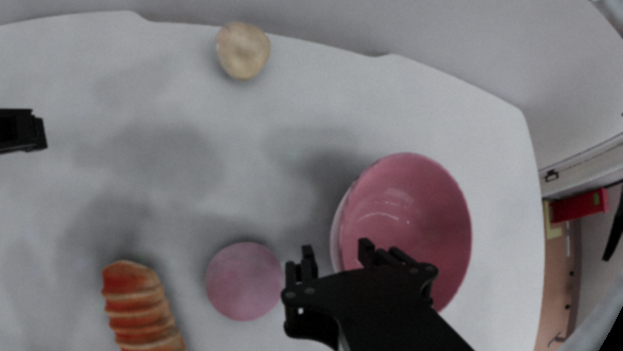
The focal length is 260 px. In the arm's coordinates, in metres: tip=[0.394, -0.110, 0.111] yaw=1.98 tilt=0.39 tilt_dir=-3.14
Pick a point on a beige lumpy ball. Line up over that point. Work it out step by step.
Beige lumpy ball: pixel (232, 48)
Where the gripper would land: (330, 253)
Gap right in the picture ≈ -0.076 m
Gap up in the picture ≈ 0.195 m
Picture right, in the arm's axes = (cos(yaw), sin(yaw)) = (cos(1.98), sin(1.98)) = (-0.398, 0.917)
Picture up, in the arm's axes = (-sin(yaw), cos(yaw)) = (-0.917, -0.398)
Move = gap right × picture right + gap up × picture up = -0.076 × (-0.398, 0.917) + 0.195 × (-0.917, -0.398) = (-0.149, -0.147) m
Target = tip + move = (0.394, -0.110) + (-0.149, -0.147) = (0.245, -0.257) m
Distance to move = √((-0.149)² + (-0.147)²) = 0.209 m
Lined up before the move (within 0.02 m)? 0.209 ≥ 0.02, so no
